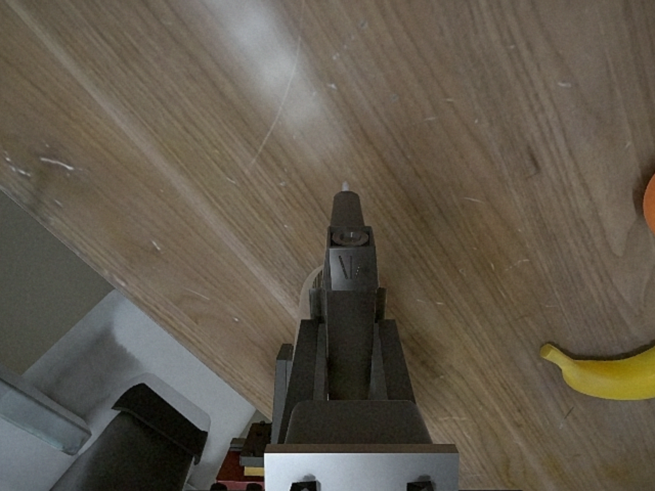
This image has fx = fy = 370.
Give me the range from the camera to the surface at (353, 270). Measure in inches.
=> 4.2 inches
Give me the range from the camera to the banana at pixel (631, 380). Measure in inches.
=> 12.7 inches
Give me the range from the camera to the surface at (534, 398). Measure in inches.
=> 15.0 inches
